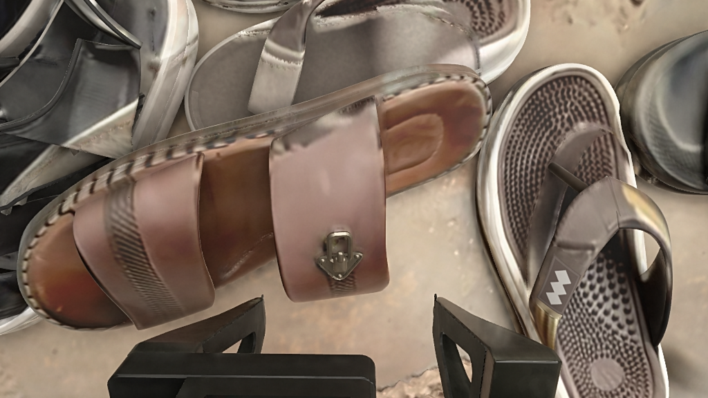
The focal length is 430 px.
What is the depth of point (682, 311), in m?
0.327
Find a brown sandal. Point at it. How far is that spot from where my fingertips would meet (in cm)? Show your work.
Where the fingertips would meet: pixel (348, 309), depth ~ 19.5 cm
Brown sandal: pixel (260, 196), depth ~ 26.1 cm
Ahead = object depth - fingertip depth = 26.1 - 19.5 = 6.6 cm
Right of the fingertips ~ -5.4 cm
Down from the fingertips ~ -5.1 cm
Total distance = sqrt(ahead**2 + right**2 + down**2) = sqrt(6.6**2 + (-5.4)**2 + (-5.1)**2) = 9.9 cm
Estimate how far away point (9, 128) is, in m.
0.204
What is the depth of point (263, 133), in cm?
22.8
